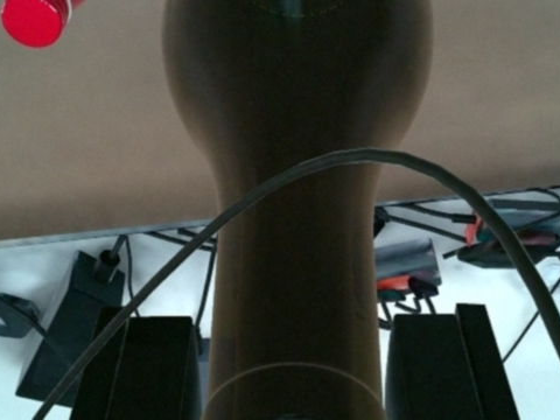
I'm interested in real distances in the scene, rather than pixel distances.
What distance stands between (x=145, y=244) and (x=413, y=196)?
0.916 feet

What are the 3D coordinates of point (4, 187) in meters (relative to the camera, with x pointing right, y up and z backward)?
(-0.266, 0.022, -0.792)

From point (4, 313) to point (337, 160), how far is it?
0.909 m

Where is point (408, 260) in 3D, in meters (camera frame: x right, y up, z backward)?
(0.132, -0.052, -0.833)

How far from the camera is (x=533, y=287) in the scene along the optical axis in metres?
0.040

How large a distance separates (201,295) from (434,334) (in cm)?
78.6

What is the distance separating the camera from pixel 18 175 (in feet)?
2.568

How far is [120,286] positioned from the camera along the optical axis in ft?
2.818

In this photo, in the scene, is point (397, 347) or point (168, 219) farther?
point (168, 219)

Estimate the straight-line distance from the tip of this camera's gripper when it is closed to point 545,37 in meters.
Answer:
0.606

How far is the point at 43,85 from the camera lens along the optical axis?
71.2 cm

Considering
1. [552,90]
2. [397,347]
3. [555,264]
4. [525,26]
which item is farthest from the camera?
[555,264]

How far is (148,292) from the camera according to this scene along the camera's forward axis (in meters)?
0.068

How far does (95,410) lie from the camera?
4.58 inches

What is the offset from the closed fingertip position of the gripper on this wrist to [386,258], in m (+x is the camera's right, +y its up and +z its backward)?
(0.107, -0.026, -0.696)

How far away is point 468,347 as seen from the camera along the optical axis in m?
0.126

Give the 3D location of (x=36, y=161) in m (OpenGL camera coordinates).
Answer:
(-0.229, 0.046, -0.771)

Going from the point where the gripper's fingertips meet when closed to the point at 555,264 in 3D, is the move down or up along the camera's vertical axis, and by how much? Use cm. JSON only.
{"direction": "down", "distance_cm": 3.4}

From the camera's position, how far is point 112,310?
13.4 cm

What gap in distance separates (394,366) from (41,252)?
77.6 cm

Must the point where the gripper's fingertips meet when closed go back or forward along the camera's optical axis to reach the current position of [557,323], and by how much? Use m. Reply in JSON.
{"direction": "back", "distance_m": 0.102}

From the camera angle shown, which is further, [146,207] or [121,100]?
[146,207]

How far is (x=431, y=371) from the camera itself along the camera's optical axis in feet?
0.398

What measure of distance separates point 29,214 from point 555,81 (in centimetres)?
51.2

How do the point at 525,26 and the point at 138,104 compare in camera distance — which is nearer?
the point at 525,26

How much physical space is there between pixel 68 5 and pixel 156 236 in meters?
0.411

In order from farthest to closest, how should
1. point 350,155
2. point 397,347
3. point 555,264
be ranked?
point 555,264 > point 397,347 > point 350,155
